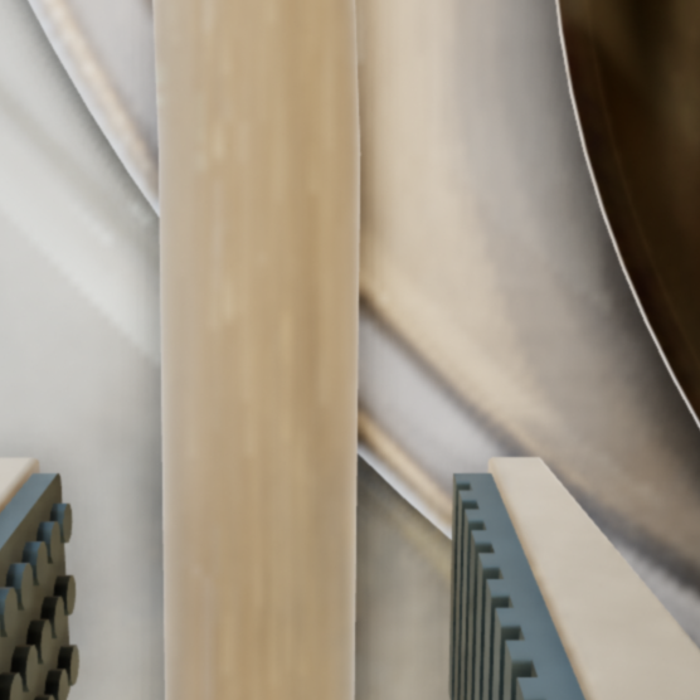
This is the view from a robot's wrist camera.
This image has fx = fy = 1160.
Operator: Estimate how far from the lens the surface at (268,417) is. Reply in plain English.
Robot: The depth is 9.6 cm.
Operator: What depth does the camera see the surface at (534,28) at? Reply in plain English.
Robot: Depth: 12.1 cm.
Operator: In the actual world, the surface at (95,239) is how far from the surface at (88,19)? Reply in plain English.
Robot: The distance is about 2.3 cm.
